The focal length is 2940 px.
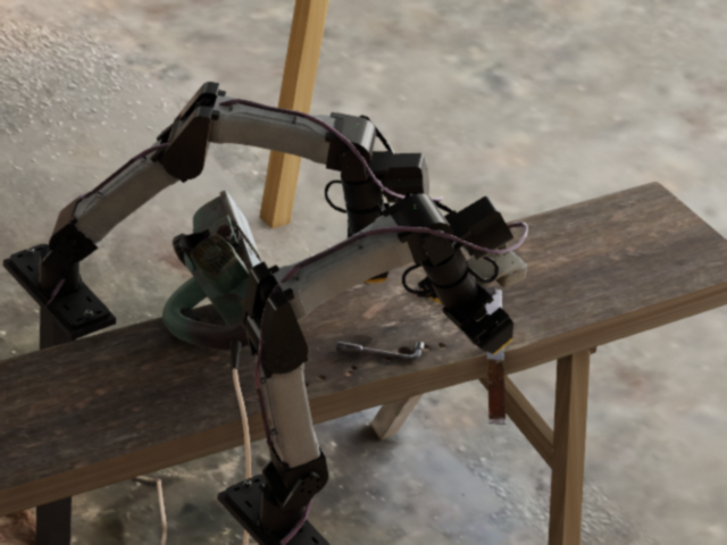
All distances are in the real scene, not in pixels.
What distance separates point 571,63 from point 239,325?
84.00 inches

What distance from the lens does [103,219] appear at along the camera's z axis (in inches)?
176.20

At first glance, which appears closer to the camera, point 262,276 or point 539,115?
point 262,276

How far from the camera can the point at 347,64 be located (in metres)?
6.29

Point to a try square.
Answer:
(499, 371)

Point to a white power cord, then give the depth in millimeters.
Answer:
[242,409], 4381 millimeters

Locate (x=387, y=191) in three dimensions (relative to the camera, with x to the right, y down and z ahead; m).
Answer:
(0.035, -0.118, 4.258)

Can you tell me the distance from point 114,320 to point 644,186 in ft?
3.18

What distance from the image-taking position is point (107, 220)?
4.48 meters

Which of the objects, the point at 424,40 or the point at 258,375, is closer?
the point at 258,375

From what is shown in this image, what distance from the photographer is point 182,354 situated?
4512 mm

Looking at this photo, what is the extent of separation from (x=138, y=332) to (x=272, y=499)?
0.49 meters

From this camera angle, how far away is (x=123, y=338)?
14.861 ft

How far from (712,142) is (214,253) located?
79.25 inches

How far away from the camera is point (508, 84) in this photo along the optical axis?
20.689 feet

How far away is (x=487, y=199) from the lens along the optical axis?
4.00 m

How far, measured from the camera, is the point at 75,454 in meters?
4.32

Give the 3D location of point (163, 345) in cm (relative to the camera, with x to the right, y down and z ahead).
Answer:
(-30.9, 11.3, 452.5)
